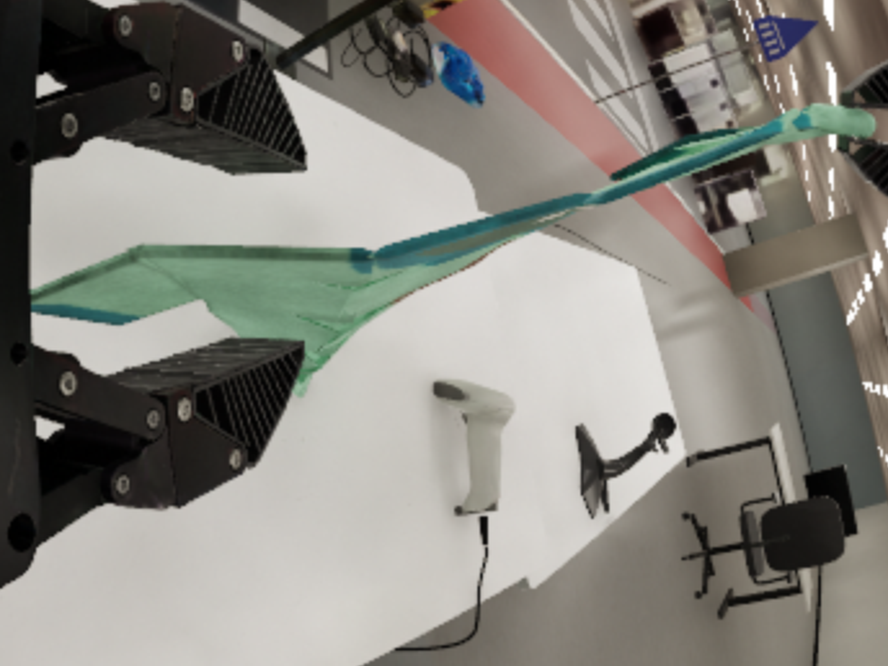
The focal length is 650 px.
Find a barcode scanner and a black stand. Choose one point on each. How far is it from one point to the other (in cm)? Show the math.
Barcode scanner: pixel (484, 416), depth ≈ 71.1 cm
Black stand: pixel (589, 455), depth ≈ 118.4 cm
Offset across the image ≈ 23.7 cm
Depth offset = 118.4 − 71.1 = 47.3 cm
Distance = √(offset across the image² + depth offset²) = √(23.7² + 47.3²) = 52.9 cm
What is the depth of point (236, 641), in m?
0.394
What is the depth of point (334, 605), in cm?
49.5
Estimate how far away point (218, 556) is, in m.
0.411
